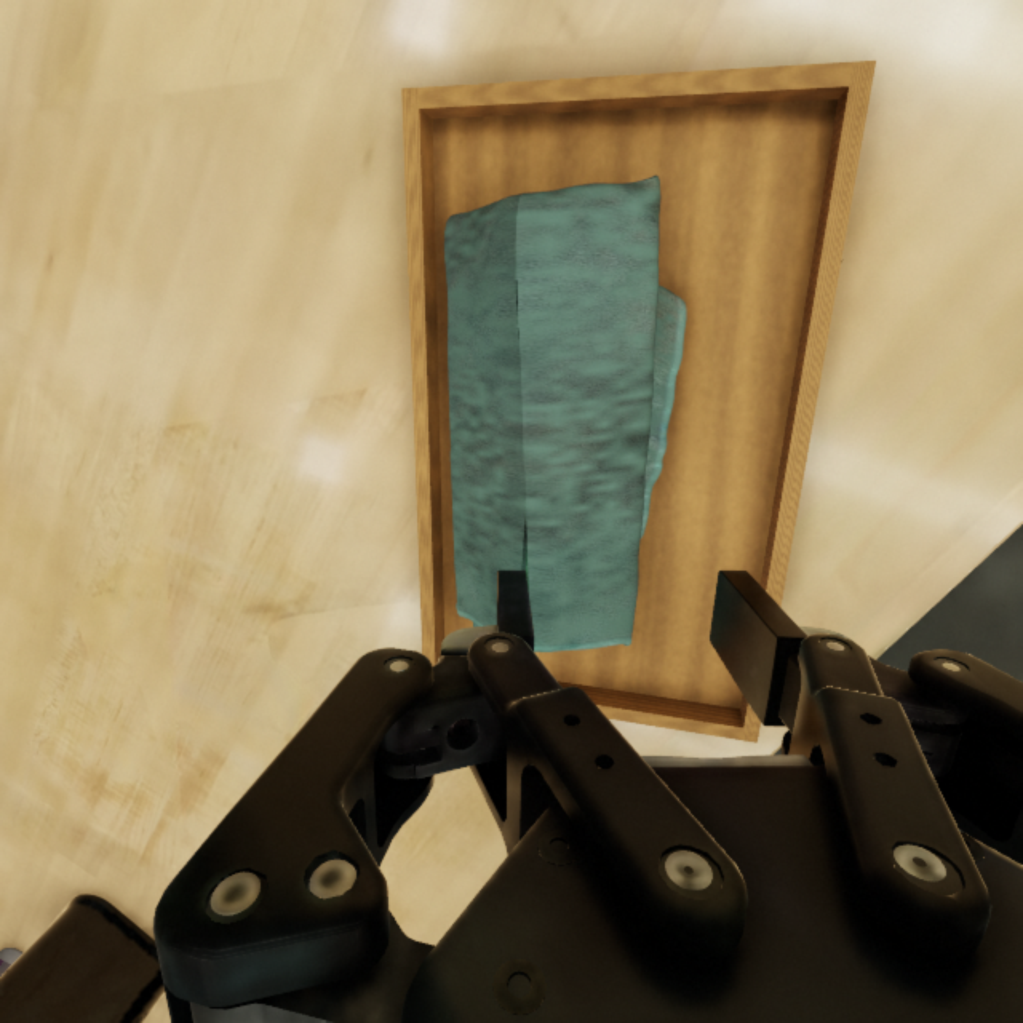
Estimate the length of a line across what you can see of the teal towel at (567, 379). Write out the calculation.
True size ≈ 19.8 cm
Opposite edges: (563, 188), (574, 650)
Size in pixels = √((574 − 563)² + (650 − 188)²) = 462 px
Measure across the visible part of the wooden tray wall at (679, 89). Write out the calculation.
True size ≈ 17.4 cm
Opposite edges: (418, 105), (850, 80)
Size in pixels = √((850 − 418)² + (105 − 80)²) = 433 px
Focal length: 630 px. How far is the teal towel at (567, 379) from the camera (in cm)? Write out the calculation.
Distance from the camera = focal length × true size / size in pixels = 630 × 19.8 / 462 = 27.0 cm
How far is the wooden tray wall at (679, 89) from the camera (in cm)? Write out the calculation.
Distance from the camera = focal length × true size / size in pixels = 630 × 17.4 / 433 = 25.3 cm
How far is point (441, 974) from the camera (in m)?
0.061
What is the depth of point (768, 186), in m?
0.269
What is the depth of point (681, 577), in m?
0.334
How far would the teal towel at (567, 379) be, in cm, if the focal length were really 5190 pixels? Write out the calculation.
Distance from the camera = focal length × true size / size in pixels = 5190 × 19.8 / 462 = 222.4 cm
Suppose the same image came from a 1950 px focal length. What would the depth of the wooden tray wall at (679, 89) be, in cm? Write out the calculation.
Distance from the camera = focal length × true size / size in pixels = 1950 × 17.4 / 433 = 78.4 cm
